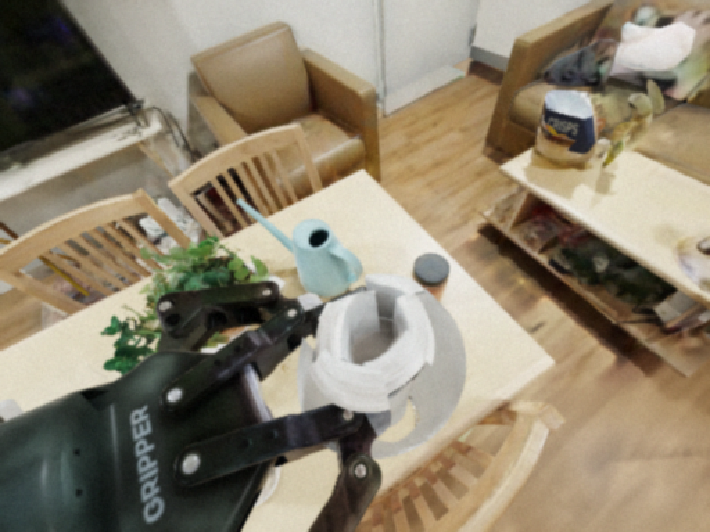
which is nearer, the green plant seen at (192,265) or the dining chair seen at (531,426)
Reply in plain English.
The dining chair is the nearer one.
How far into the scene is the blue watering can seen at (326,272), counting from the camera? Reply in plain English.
Estimated at 63.3 centimeters.
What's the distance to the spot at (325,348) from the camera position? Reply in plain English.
The spot at (325,348) sits about 12.3 centimeters away.
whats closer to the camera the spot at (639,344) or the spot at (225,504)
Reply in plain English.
It's the spot at (225,504).
